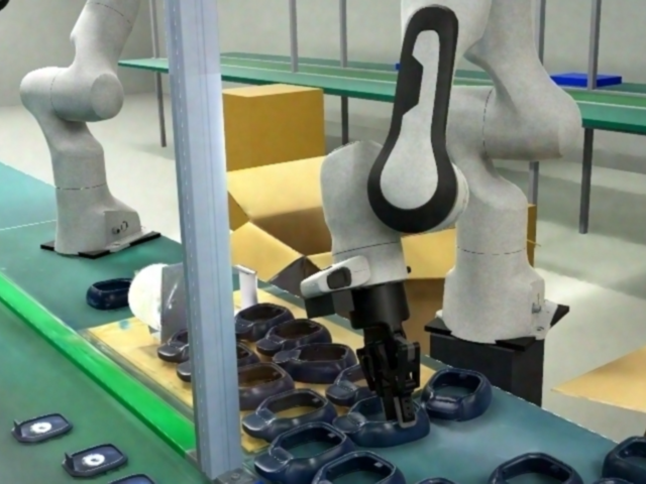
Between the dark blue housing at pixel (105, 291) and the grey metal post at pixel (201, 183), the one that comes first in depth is the grey metal post.
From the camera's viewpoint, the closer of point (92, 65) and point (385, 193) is point (385, 193).
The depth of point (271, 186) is 85.8 inches.
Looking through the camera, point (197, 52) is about 34.7 inches away.
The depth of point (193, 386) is 39.6 inches.
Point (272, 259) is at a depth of 72.6 inches.
